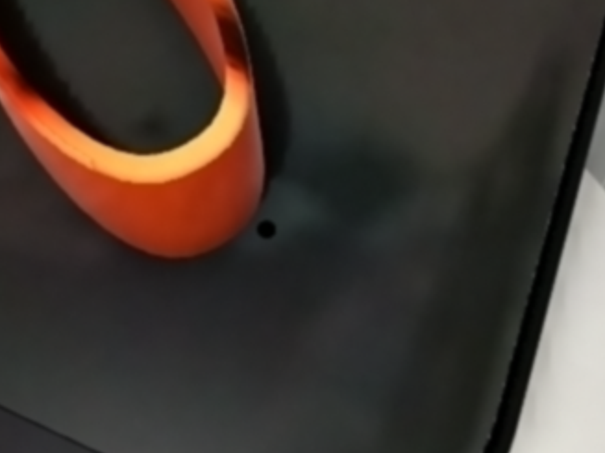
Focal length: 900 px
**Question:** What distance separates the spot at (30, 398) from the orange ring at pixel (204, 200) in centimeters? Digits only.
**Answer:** 4.4

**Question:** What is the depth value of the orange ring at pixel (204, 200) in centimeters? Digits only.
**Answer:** 14.6

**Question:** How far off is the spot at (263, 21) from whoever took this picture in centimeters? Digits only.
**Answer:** 18.3

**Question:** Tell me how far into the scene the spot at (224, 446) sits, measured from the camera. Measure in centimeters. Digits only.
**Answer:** 14.9

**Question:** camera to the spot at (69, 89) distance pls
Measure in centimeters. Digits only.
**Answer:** 17.4

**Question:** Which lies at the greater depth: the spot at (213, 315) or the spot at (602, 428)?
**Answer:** spot at (602, 428)

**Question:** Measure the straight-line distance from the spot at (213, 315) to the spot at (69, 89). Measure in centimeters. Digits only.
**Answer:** 5.5

